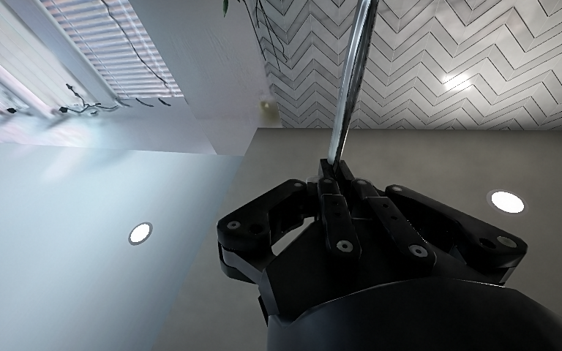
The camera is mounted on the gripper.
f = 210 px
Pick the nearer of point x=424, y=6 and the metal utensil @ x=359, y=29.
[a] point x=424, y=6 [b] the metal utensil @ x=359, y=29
[b]
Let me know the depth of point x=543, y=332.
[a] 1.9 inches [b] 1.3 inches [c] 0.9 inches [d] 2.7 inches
[b]
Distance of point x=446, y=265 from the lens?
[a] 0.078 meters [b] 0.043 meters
[a]
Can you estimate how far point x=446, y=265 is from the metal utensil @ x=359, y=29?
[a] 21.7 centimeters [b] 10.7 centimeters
[b]
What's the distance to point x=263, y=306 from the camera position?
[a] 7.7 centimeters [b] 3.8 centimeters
[a]
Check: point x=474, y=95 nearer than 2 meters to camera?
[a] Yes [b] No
[a]
